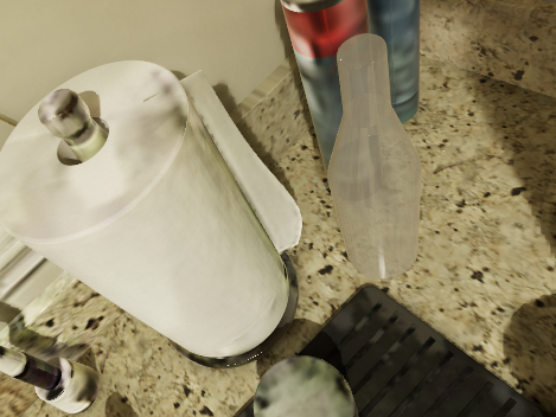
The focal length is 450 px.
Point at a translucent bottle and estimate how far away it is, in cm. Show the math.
Pixel: (363, 159)
Edge pixels: (330, 155), (418, 155)
Span in the image = 418 - 330 = 88 px
Real span ≈ 6.8 cm
Depth = focal length × real span / span in the image = 450 × 6.8 / 88 = 34.8 cm
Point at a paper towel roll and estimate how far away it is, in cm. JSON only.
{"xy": [164, 178], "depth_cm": 27.0}
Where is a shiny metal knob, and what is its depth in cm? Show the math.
Pixel: (65, 123)
Edge pixels: (59, 137), (88, 108)
Span in the image = √((88 - 59)² + (137 - 108)²) = 41 px
Real span ≈ 2.7 cm
Depth = focal length × real span / span in the image = 450 × 2.7 / 41 = 29.6 cm
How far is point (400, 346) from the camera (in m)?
0.43
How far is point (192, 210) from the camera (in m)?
0.30
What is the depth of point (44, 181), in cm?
30.3
